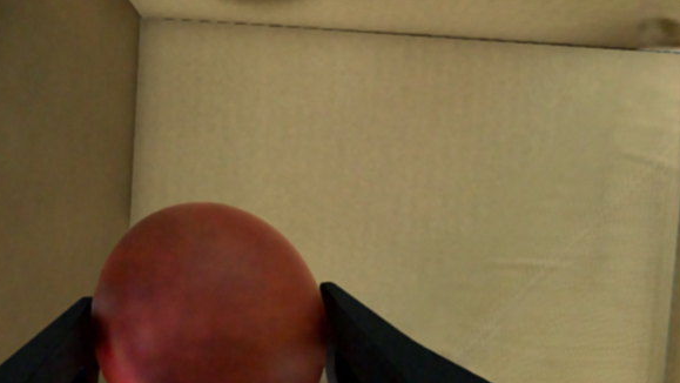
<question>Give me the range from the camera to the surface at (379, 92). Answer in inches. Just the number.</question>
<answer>9.8</answer>
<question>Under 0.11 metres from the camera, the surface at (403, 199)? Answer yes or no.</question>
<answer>no</answer>
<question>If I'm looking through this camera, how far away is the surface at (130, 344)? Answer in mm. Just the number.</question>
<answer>83</answer>
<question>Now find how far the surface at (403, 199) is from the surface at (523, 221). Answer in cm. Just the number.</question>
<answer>6.0</answer>
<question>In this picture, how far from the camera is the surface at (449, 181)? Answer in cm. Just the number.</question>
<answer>25.9</answer>
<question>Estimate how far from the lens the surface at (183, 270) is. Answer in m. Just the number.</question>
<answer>0.085</answer>
